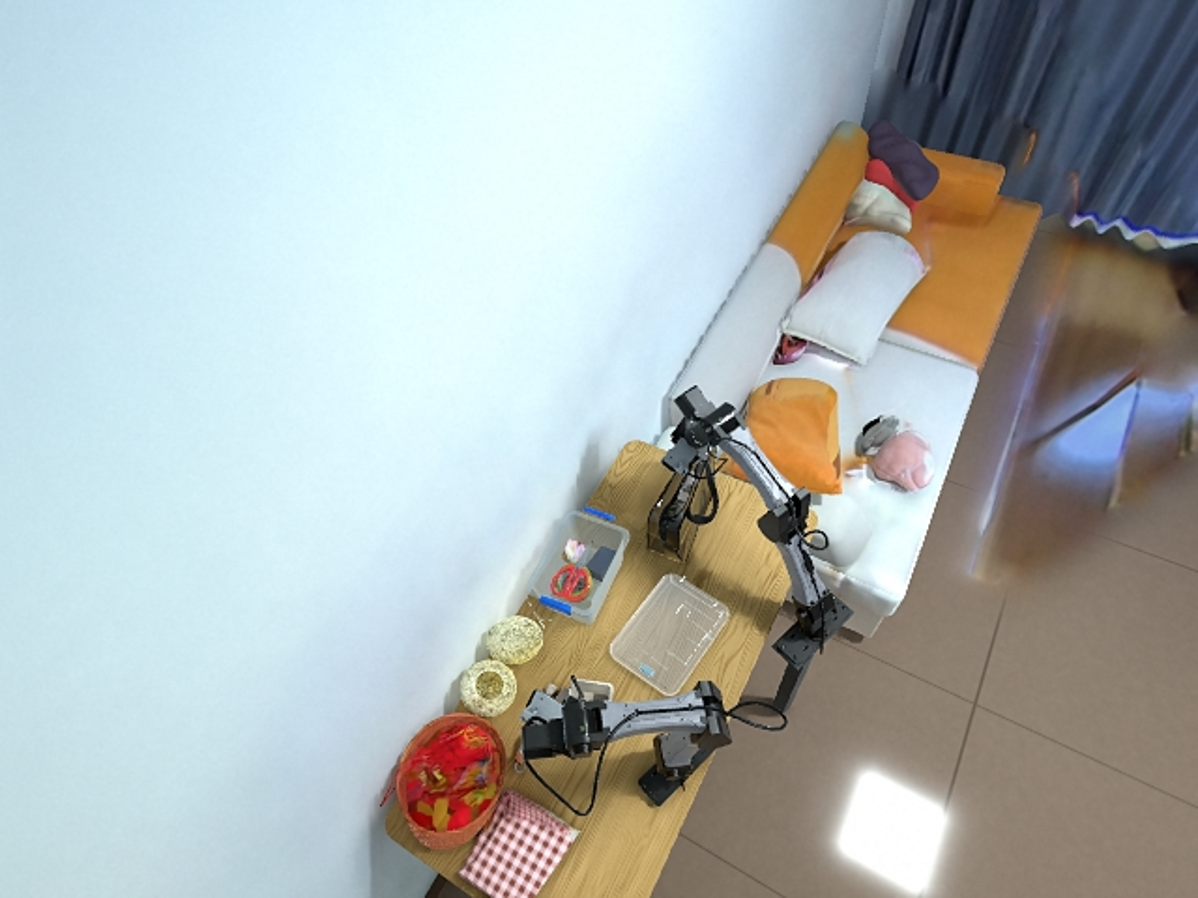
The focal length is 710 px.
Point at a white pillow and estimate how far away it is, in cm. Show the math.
Position in the image: (878, 264)
Endpoints: (820, 270), (890, 317)
Size in the image = √((890 - 820)² + (317 - 270)²) = 84 px
Real size ≈ 31.2 cm
Distance from the camera = focal length · real size / size in the image = 710 · 31.2 / 84 = 263.7 cm
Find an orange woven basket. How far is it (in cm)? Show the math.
Position in the image: (425, 837)
Endpoints: (402, 756), (495, 803)
Size in the image = √((495 - 402)² + (803 - 756)²) = 104 px
Real size ≈ 23.9 cm
Distance from the camera = focal length · real size / size in the image = 710 · 23.9 / 104 = 163.2 cm
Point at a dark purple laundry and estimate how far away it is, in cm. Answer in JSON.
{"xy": [908, 176], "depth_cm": 282.2}
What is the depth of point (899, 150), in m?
2.871
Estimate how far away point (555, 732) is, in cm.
124.2
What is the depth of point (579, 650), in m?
1.790
